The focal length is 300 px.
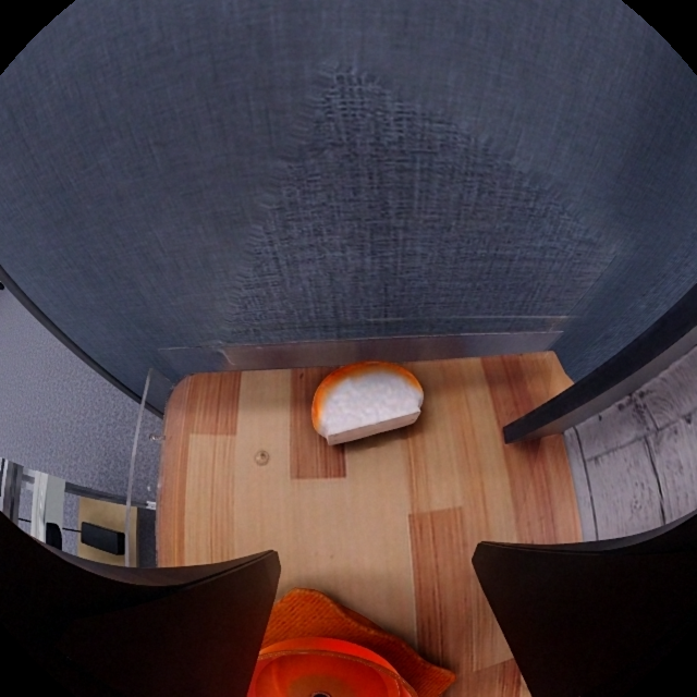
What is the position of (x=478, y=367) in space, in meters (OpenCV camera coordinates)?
(0.084, 0.012, 0.184)

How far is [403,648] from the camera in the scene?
96 millimetres

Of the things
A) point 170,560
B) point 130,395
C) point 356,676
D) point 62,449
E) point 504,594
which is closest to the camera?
point 504,594

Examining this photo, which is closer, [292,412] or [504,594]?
[504,594]

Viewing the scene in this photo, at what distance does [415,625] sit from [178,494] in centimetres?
14.7

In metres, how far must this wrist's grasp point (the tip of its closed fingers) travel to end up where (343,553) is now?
0.050

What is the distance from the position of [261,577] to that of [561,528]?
6.61 inches

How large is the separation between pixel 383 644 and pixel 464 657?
0.049 meters

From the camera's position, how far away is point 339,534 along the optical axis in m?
0.135

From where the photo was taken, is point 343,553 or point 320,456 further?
point 320,456

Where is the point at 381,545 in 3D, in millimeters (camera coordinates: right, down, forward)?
(17, 99, 132)

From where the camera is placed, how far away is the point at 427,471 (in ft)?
0.498

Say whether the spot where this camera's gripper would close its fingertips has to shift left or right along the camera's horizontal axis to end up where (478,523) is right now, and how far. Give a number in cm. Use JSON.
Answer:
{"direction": "right", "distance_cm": 5.9}

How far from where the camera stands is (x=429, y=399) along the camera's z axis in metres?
0.173

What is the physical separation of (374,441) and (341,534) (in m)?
0.053

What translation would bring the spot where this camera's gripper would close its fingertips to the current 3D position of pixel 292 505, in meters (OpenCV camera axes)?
(-0.040, 0.006, 0.052)

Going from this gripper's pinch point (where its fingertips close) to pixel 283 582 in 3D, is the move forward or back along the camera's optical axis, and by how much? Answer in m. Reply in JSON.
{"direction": "forward", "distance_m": 0.030}

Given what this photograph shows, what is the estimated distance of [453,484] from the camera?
14.7 cm

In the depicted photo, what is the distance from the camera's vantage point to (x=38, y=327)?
3.081 feet

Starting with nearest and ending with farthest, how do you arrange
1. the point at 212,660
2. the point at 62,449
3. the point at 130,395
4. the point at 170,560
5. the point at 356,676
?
the point at 212,660 → the point at 356,676 → the point at 170,560 → the point at 130,395 → the point at 62,449

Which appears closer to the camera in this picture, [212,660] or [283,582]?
[212,660]

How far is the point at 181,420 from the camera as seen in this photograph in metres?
0.164

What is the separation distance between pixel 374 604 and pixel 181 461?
0.432 feet

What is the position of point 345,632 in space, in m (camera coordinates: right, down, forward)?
(-0.001, 0.136, 0.101)

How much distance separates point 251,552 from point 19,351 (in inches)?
68.60

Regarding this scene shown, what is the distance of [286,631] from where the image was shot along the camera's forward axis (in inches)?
3.98

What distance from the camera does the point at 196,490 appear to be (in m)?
0.143
